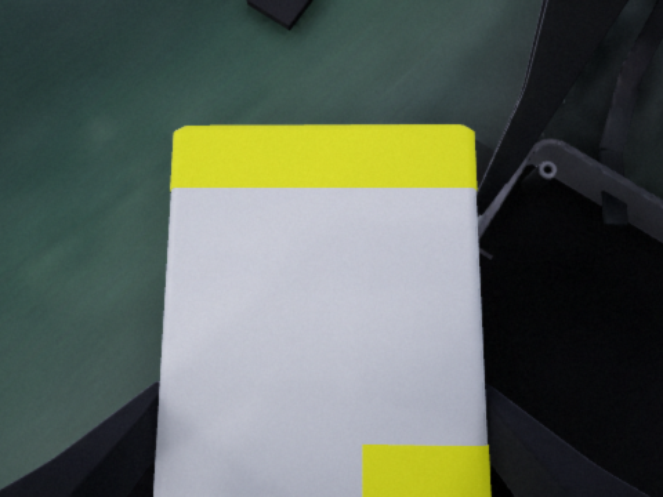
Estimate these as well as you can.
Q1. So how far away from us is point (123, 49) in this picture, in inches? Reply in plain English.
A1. Estimated at 7.0 inches.

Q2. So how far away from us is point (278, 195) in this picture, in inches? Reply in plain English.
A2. Estimated at 4.3 inches.

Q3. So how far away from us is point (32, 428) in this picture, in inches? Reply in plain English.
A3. Estimated at 6.2 inches.

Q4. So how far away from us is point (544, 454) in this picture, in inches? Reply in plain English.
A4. Estimated at 3.2 inches.

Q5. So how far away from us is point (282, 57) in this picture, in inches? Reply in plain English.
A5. Estimated at 7.0 inches.

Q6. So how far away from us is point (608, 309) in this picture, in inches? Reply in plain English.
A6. Estimated at 6.0 inches.

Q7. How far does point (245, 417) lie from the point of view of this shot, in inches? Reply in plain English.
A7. I'd say 4.0 inches.

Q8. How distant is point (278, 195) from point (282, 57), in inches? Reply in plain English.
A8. Estimated: 3.3 inches.

